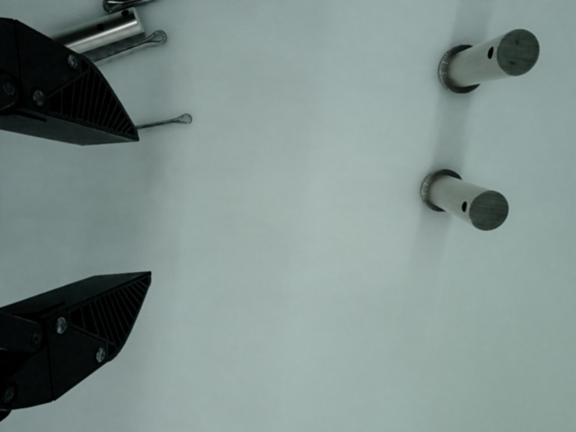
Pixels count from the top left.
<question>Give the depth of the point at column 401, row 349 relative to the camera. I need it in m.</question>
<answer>About 0.291 meters.</answer>
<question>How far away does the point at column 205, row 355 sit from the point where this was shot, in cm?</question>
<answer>About 29.3 centimeters.</answer>
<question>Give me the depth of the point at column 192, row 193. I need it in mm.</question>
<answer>About 270 millimeters.</answer>
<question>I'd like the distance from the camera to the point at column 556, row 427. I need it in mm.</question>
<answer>About 304 millimeters.</answer>
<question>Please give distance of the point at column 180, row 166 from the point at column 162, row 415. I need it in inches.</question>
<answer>About 6.9 inches.</answer>
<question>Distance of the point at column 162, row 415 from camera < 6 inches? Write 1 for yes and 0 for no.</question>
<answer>0</answer>
